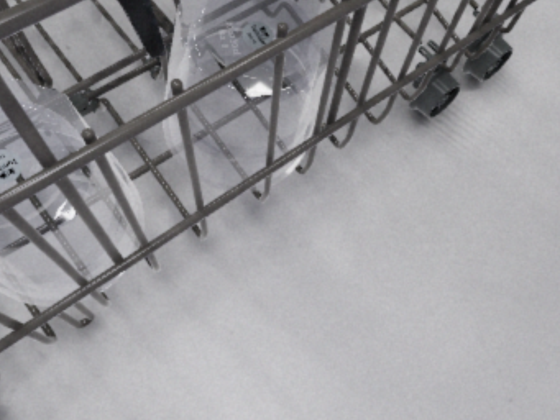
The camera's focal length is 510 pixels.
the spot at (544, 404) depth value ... 28.0 centimetres
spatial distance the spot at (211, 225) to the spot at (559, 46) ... 29.8 centimetres
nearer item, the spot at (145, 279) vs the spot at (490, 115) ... the spot at (145, 279)
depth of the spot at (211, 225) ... 31.3 centimetres
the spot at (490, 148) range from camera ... 34.7 centimetres
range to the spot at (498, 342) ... 29.3 centimetres
